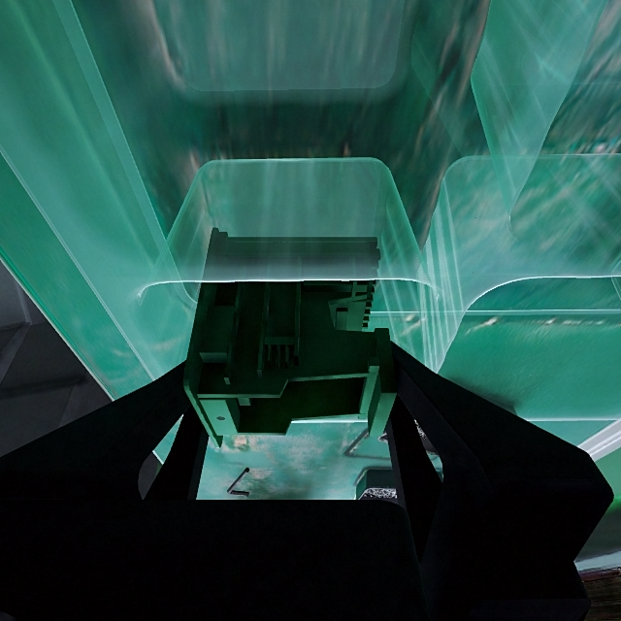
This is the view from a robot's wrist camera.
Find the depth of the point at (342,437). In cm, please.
37.3 cm
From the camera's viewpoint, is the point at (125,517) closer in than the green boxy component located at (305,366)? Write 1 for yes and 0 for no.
1
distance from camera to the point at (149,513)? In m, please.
0.062 m
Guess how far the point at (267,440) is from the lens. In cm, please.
37.9 cm
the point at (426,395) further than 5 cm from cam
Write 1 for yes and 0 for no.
1
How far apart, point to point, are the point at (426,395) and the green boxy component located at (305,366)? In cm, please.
3.9 cm
